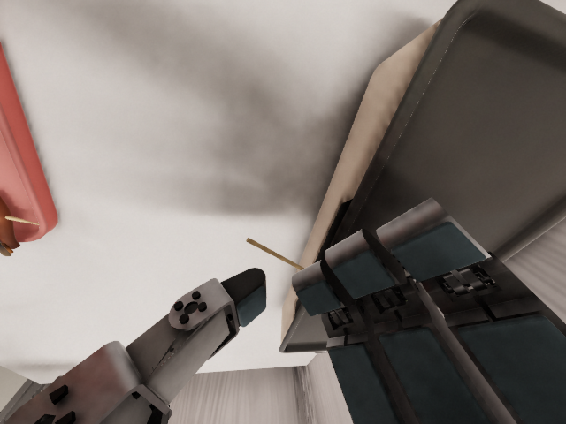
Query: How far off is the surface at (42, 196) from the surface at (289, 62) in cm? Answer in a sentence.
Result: The 3D distance between the surface at (289, 62) and the surface at (42, 196) comes to 23.1 cm.
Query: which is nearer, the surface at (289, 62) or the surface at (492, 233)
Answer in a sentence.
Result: Depth-wise, of the surface at (289, 62) and the surface at (492, 233), the nearer is the surface at (289, 62).
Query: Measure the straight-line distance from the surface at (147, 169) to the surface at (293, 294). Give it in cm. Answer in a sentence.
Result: From the surface at (147, 169) to the surface at (293, 294) it is 21.5 cm.
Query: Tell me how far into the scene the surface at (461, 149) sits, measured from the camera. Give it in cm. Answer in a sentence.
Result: The surface at (461, 149) lies at roughly 10.3 cm from the camera.
